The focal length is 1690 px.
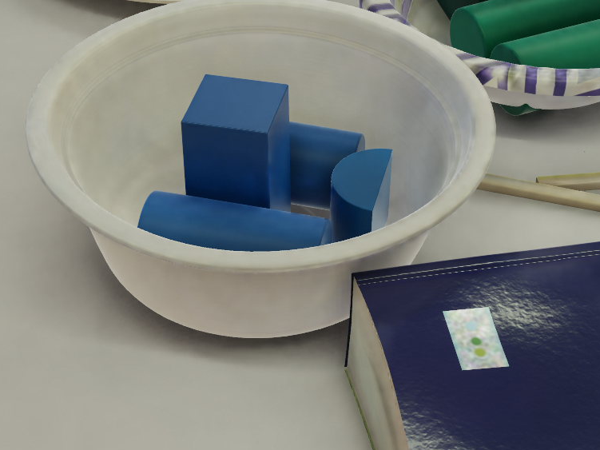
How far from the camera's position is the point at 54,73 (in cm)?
58.1

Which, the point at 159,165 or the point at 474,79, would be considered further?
the point at 159,165

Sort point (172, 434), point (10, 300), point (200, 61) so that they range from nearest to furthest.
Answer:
point (172, 434)
point (10, 300)
point (200, 61)

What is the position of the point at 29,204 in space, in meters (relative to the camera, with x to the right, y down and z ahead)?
(-0.098, -0.008, 0.621)

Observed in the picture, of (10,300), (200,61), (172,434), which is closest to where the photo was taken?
(172,434)

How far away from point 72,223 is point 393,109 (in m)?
0.123

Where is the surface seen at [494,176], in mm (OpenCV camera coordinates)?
(73, -18, 632)

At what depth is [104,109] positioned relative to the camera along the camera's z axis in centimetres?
59.8

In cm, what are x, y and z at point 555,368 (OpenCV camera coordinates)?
(7.5, 4.2, 49.5)

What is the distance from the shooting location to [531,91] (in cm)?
62.7

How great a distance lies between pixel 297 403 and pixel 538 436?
0.098m

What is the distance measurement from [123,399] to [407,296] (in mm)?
99

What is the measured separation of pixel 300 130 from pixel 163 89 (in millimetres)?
56

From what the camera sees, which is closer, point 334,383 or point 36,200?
point 334,383

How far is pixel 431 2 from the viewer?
0.721 metres

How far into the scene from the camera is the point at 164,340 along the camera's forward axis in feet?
1.854

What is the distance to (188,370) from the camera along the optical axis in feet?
1.818

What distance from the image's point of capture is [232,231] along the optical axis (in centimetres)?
54.7

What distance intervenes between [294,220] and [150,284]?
0.051 m

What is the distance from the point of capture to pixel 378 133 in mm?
618

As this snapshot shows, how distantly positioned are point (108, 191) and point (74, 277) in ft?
0.111

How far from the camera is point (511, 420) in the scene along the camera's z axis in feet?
1.567

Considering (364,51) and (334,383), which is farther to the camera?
(364,51)
